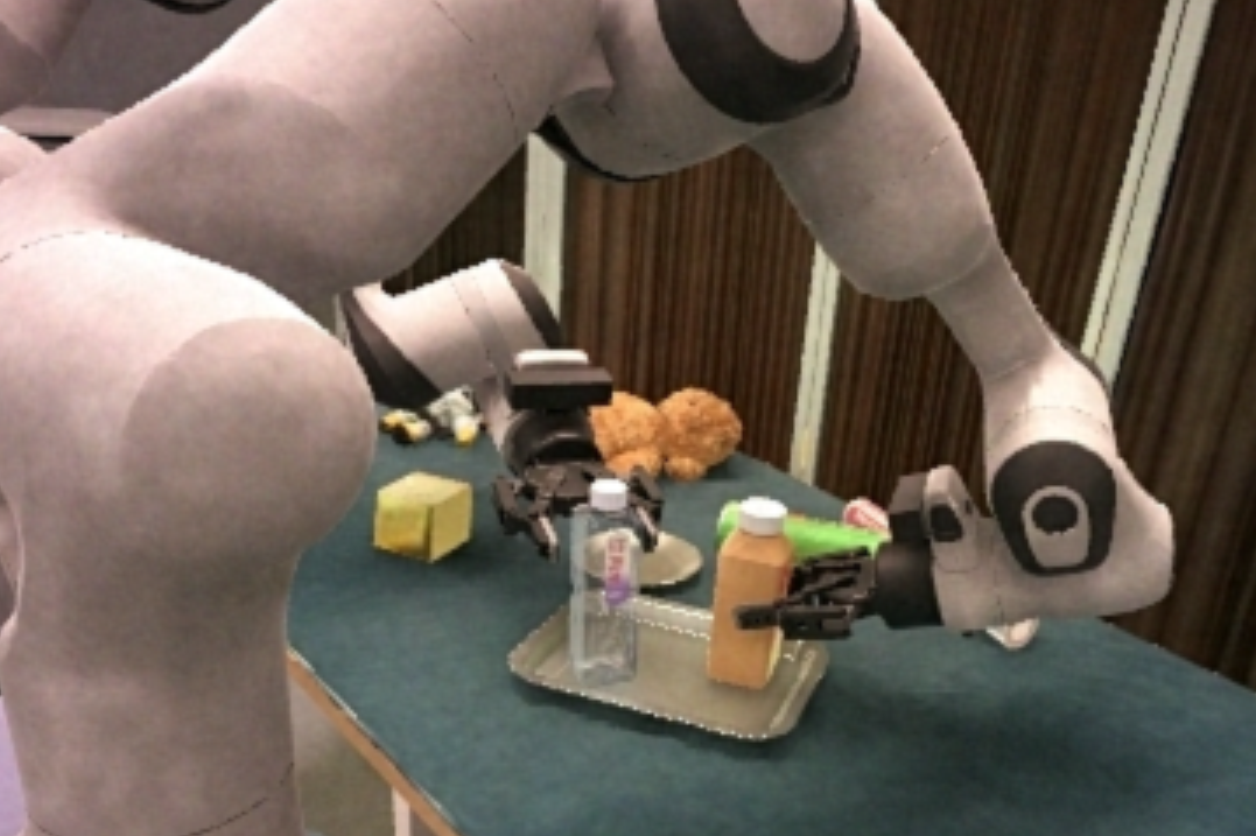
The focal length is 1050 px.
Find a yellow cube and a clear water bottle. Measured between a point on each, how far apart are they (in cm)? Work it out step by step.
Yellow cube: at (411, 501), depth ≈ 104.0 cm
Clear water bottle: at (596, 543), depth ≈ 82.1 cm
Gap in the image plane ≈ 22.6 cm
Depth gap = 104.0 - 82.1 = 21.9 cm
Total distance = √(gap in the image plane² + depth gap²) = √(22.6² + 21.9²) = 31.5 cm
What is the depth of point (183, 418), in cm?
33.2
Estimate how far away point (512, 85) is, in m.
0.47
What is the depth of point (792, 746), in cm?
83.5
